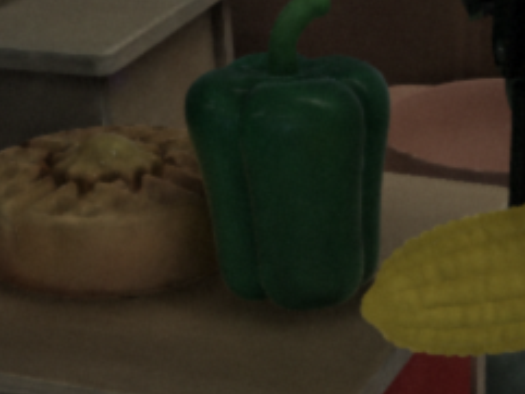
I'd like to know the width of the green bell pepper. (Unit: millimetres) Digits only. 47
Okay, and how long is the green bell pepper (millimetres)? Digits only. 68
